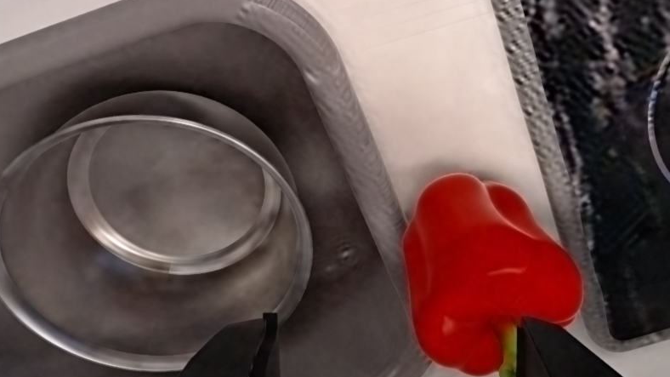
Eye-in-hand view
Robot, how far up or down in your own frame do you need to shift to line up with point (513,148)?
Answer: 0.039m up.
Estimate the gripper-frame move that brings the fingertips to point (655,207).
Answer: 0.094m to the right; 0.017m up; 0.084m forward.
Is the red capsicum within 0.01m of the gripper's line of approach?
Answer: Nope.
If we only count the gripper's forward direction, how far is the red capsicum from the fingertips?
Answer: 0.034m.
